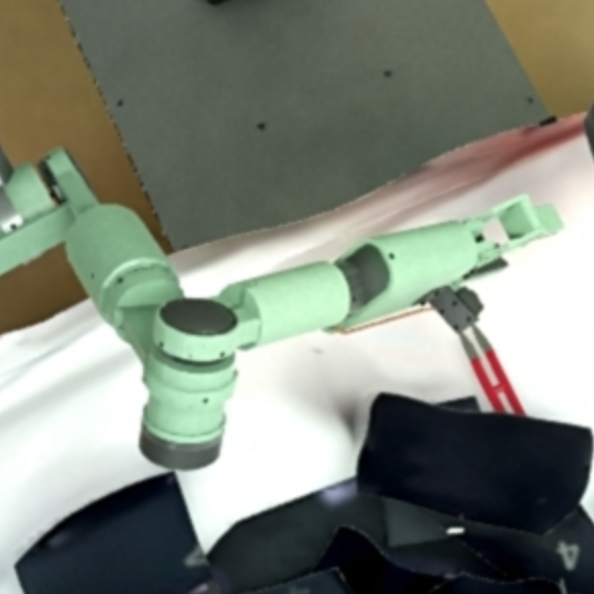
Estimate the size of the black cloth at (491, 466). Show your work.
Physical size ≈ 22.0 cm
Edge pixels: (363, 441), (587, 486)
Size in the image = sqrt((587 - 363)^2 + (486 - 441)^2) = 228 px
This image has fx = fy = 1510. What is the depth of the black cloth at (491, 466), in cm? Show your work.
Distance = focal length * physical size / size in the image = 1510 * 22.0 / 228 = 145.7 cm
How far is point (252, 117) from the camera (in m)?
2.017
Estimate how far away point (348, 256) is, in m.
1.087
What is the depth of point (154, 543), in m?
1.446
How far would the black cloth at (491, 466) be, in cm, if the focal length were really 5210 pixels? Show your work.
Distance = focal length * physical size / size in the image = 5210 * 22.0 / 228 = 502.7 cm
